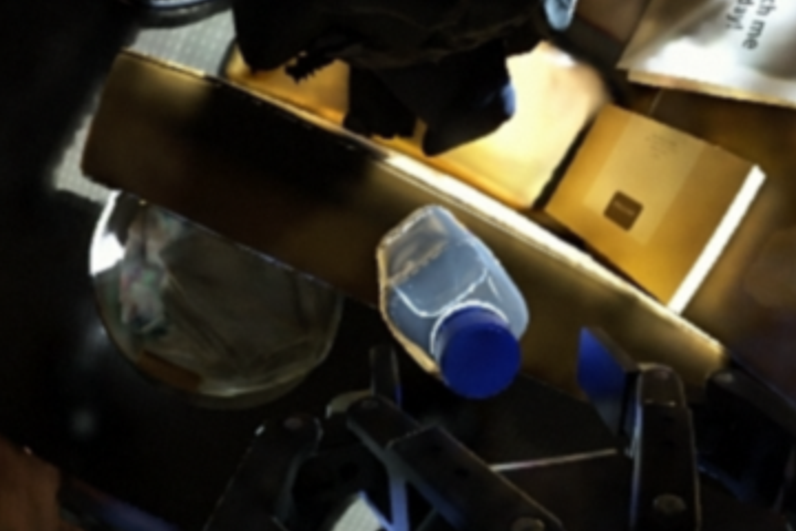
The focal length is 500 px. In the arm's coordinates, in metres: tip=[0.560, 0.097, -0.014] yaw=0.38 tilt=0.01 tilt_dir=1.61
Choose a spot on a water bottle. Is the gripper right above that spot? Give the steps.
Water bottle: at (434, 255)
Going straight down, the gripper lands at: (481, 347)
Gap right in the picture ≈ -0.010 m
Gap up in the picture ≈ 0.021 m
Picture right, in the arm's axes = (cos(yaw), sin(yaw)) = (cos(0.38), sin(0.38)) = (0.929, 0.371)
Picture up, in the arm's axes = (-sin(yaw), cos(yaw)) = (-0.371, 0.929)
Move = gap right × picture right + gap up × picture up = -0.010 × (0.929, 0.371) + 0.021 × (-0.371, 0.929) = (-0.017, 0.016) m
Target = tip + move = (0.560, 0.097) + (-0.017, 0.016) = (0.543, 0.113) m
Distance to move = √((-0.017)² + 0.016²) = 0.023 m
Lined up (within 0.02 m)? 0.023 ≥ 0.02, so no
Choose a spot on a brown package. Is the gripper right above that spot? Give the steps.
Brown package: at (631, 180)
Going straight down, the gripper lands at: (481, 347)
Gap right in the picture ≈ 0.234 m
Gap up in the picture ≈ 0.027 m
Picture right, in the arm's axes = (cos(yaw), sin(yaw)) = (cos(0.38), sin(0.38)) = (0.929, 0.371)
Picture up, in the arm's axes = (-sin(yaw), cos(yaw)) = (-0.371, 0.929)
Move = gap right × picture right + gap up × picture up = 0.234 × (0.929, 0.371) + 0.027 × (-0.371, 0.929) = (0.207, 0.112) m
Target = tip + move = (0.560, 0.097) + (0.207, 0.112) = (0.767, 0.209) m
Distance to move = √(0.207² + 0.112²) = 0.235 m
Lined up (within 0.02 m)? 0.235 ≥ 0.02, so no
